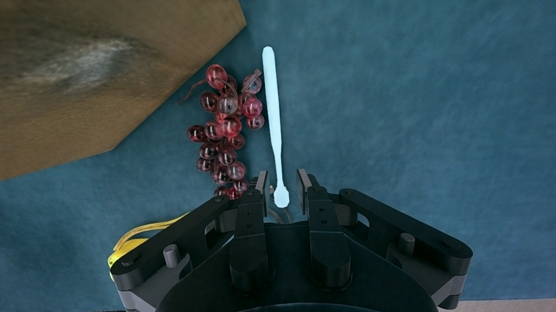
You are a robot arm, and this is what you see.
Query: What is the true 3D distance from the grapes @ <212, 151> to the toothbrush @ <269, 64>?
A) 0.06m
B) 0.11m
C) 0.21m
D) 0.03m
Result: B
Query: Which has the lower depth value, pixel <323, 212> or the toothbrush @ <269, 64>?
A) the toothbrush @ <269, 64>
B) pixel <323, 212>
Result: B
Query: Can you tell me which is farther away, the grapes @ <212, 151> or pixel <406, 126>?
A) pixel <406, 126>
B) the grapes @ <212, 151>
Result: A
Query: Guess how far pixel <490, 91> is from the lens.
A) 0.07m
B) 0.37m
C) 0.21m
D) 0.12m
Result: C
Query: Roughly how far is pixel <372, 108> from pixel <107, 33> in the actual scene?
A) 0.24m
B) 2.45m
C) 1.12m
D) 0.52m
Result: A
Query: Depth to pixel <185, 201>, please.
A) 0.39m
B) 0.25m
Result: B
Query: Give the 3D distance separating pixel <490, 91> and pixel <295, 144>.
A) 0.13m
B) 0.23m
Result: B
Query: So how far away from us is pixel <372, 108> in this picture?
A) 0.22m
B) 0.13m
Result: A
